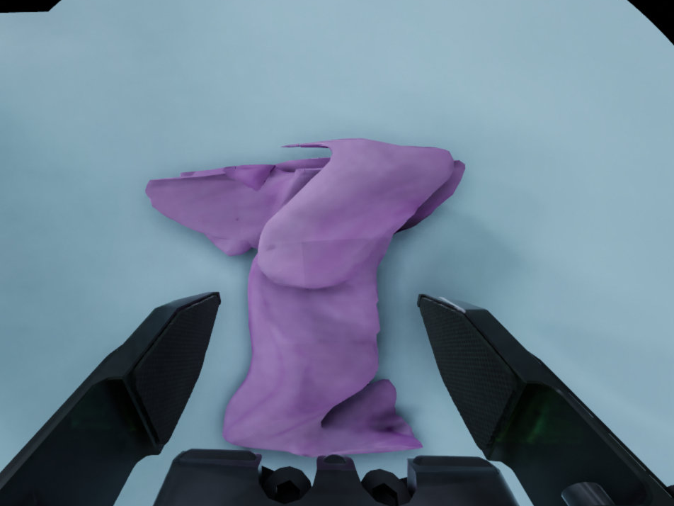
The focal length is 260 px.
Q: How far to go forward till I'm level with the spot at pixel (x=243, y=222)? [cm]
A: Approx. 4.2 centimeters.
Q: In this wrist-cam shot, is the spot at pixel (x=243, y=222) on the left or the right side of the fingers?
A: Pretty sure it's left.
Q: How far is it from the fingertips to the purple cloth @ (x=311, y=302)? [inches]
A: 0.5 inches, roughly.
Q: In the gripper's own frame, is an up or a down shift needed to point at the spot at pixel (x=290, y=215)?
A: It's up in the gripper's frame.
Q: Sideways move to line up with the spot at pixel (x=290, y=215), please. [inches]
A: 0.5 inches to the left or so.
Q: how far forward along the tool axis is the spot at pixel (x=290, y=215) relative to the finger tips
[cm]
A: Estimated 1.4 centimeters.
